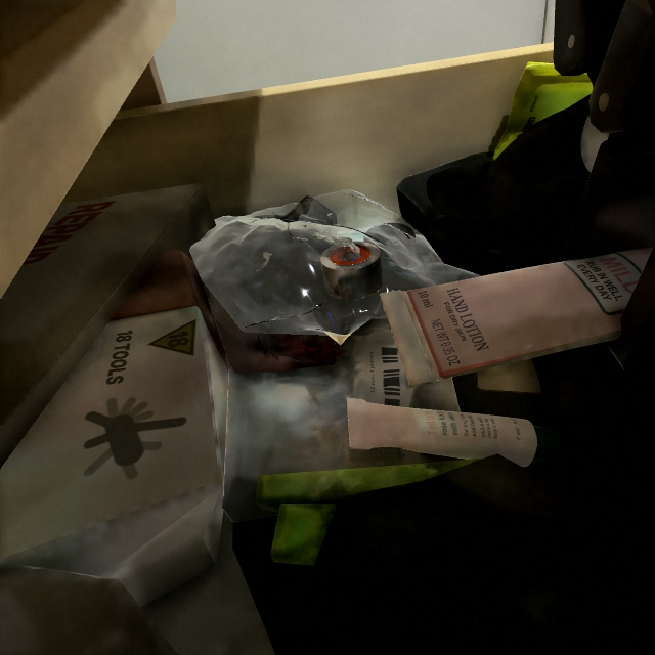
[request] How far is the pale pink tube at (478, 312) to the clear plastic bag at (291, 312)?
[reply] 4.0 inches
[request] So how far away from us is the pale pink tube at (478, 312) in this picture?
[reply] 5.1 inches
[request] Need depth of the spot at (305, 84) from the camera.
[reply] 11.2 inches
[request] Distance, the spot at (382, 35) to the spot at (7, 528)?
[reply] 43.4 inches
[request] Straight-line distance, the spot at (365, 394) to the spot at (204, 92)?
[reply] 40.1 inches
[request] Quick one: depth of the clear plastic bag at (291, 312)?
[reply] 8.6 inches
